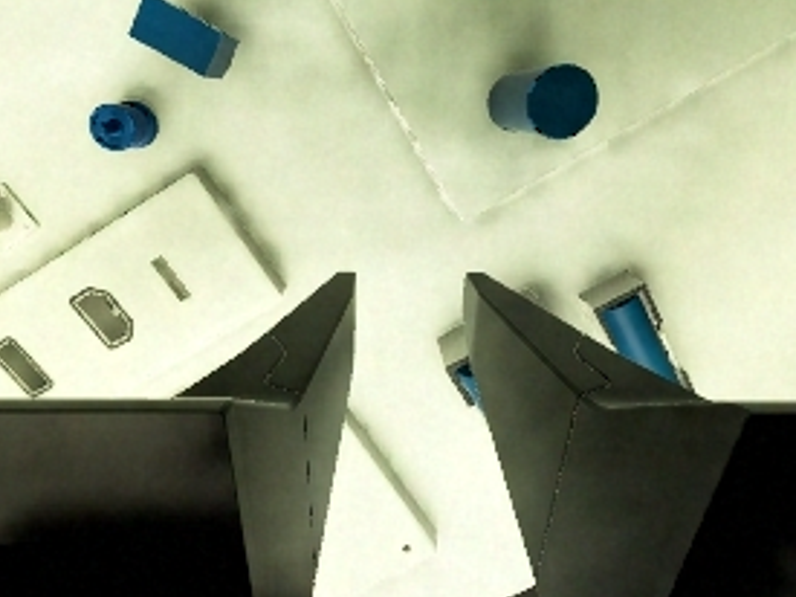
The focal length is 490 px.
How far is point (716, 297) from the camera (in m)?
0.18
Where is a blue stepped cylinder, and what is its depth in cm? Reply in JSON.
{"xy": [120, 134], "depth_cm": 14.4}
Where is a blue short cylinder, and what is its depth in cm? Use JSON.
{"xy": [528, 102], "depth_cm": 10.8}
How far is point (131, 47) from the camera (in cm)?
15.0
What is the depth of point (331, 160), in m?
0.16
